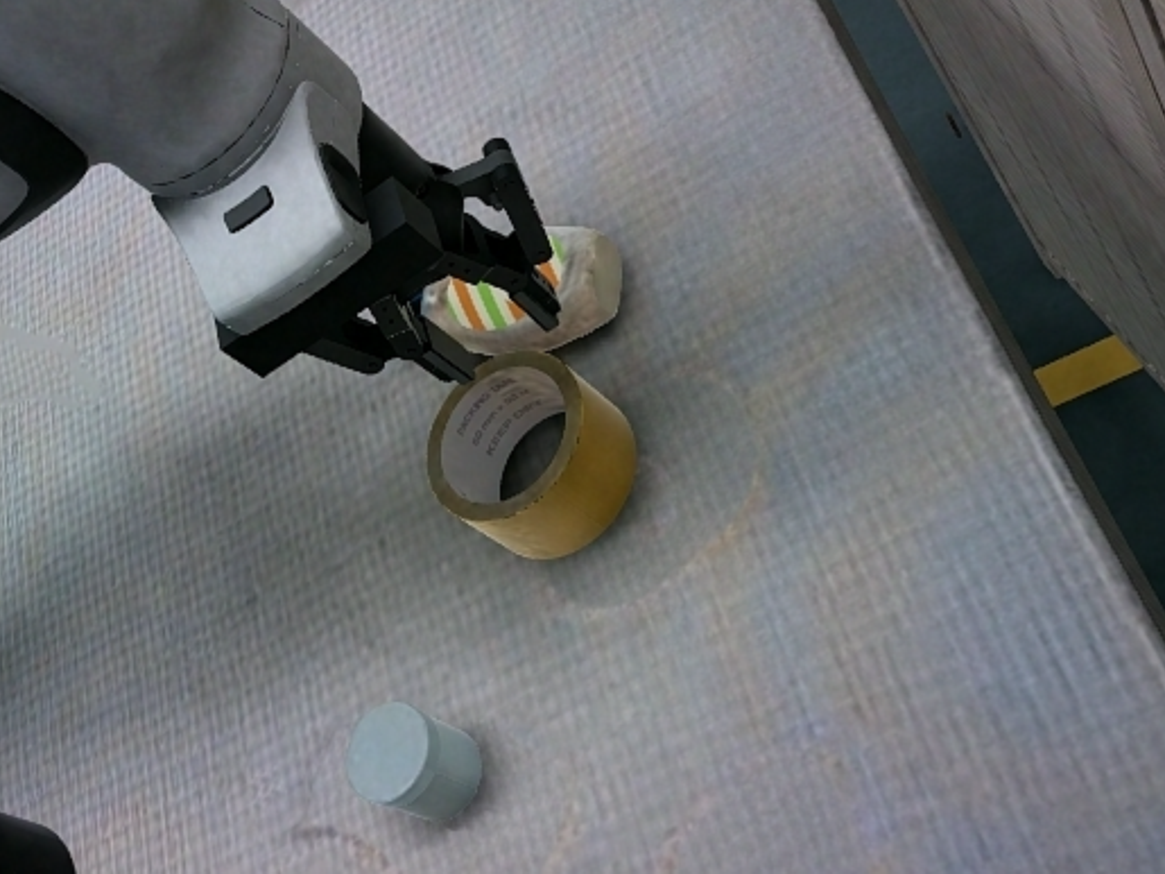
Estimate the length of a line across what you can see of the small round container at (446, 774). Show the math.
Actual size ≈ 4.5 cm
Edges: (428, 819), (463, 733)
Size in the image = sqrt((463 - 428)^2 + (819 - 733)^2) = 93 px
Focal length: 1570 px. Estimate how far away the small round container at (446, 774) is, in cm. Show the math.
Distance from the camera = focal length * actual size / size in the image = 1570 * 4.5 / 93 = 76.0 cm
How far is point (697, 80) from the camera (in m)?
0.899
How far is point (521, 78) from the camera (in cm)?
98.2
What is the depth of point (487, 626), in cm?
82.1
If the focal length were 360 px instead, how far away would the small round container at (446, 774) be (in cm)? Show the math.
Distance from the camera = focal length * actual size / size in the image = 360 * 4.5 / 93 = 17.4 cm
